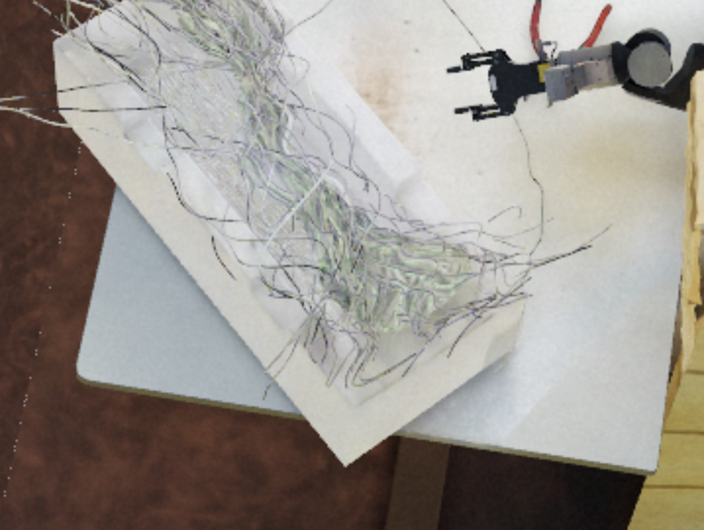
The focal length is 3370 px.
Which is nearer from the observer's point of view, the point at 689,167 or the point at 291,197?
the point at 689,167

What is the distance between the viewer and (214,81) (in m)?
4.606

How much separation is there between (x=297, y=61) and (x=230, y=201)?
10.08 inches

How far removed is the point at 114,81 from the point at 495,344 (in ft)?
2.002

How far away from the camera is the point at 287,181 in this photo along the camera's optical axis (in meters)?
4.427

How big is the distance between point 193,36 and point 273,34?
0.118 m

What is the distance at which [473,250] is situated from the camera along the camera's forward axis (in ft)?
14.368

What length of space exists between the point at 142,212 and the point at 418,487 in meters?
0.852

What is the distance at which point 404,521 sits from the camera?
5.209 meters

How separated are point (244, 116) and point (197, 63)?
0.306ft

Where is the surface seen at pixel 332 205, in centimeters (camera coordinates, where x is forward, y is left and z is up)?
(441.9, 2.6, 7.8)

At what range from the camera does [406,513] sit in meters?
5.215

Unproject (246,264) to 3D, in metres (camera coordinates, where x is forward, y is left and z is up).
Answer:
(4.340, 0.136, 0.001)

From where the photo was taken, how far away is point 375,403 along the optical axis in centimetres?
430.6

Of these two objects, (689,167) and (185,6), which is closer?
(689,167)

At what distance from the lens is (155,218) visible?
455.7 cm

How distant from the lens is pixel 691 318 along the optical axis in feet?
14.012

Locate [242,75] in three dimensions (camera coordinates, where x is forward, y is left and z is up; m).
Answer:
(4.454, 0.145, 0.250)

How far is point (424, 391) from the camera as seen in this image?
440.5 centimetres

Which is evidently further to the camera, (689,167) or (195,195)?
(195,195)

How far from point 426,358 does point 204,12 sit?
1.850 feet
